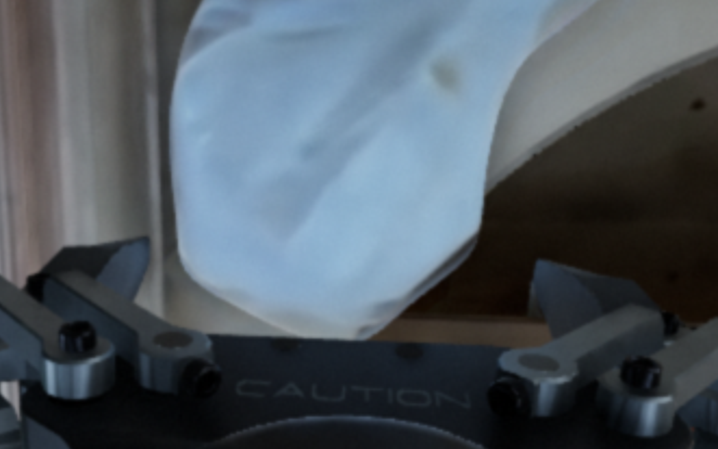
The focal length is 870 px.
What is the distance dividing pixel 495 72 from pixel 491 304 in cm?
55.3

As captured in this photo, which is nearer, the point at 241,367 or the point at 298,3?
the point at 241,367

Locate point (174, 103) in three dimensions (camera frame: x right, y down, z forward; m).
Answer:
(-0.057, -0.037, 0.266)

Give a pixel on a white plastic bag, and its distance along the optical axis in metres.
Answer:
(350, 33), 0.232 metres

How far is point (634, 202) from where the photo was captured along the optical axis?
0.652m

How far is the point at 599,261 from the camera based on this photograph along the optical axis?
71.2 centimetres

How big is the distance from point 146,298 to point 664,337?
189 mm

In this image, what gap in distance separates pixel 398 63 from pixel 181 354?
0.131 m

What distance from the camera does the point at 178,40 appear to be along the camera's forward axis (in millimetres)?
302

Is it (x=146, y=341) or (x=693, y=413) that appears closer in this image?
(x=146, y=341)

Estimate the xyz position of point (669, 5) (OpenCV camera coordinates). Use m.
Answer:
(0.095, -0.067, 0.281)

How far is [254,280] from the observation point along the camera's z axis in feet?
0.879

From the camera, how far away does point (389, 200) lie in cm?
25.2

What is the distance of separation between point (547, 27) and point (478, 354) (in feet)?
0.416

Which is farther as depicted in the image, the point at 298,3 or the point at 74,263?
the point at 298,3

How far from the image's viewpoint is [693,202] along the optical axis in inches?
25.44

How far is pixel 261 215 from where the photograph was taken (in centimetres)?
25.9

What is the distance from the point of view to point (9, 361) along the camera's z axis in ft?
0.504
